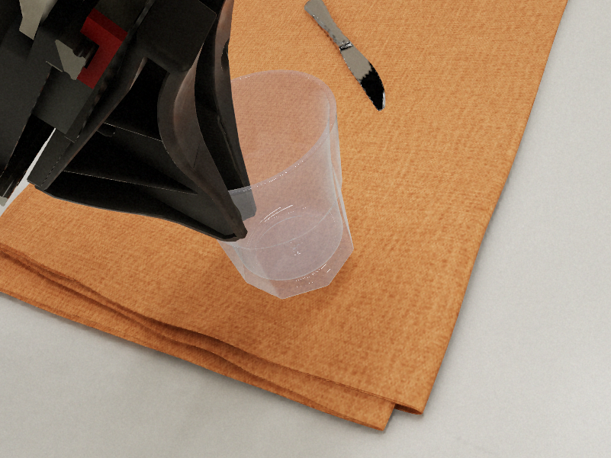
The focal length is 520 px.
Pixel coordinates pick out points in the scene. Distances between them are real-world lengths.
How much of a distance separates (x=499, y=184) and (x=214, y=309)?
178 millimetres

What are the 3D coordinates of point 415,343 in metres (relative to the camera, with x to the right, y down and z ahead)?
(0.053, 0.056, 0.252)

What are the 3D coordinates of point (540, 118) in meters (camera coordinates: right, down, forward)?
(0.146, -0.069, 0.336)

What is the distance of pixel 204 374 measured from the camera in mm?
290

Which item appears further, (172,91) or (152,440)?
(152,440)

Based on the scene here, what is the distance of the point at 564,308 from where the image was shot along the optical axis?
0.255m

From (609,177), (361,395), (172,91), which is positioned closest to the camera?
(172,91)

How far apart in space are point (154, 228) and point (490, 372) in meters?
0.239

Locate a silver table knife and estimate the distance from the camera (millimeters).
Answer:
(370, 76), 405 millimeters

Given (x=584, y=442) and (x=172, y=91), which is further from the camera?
(x=584, y=442)

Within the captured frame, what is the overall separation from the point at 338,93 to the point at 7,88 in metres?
0.311

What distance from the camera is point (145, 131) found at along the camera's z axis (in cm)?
14.5

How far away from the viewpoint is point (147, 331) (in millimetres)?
310

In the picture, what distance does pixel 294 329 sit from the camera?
279 millimetres

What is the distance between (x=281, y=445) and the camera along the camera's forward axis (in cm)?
25.2

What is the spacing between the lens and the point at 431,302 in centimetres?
26.3

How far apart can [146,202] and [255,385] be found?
0.393ft

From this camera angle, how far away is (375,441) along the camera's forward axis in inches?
9.45
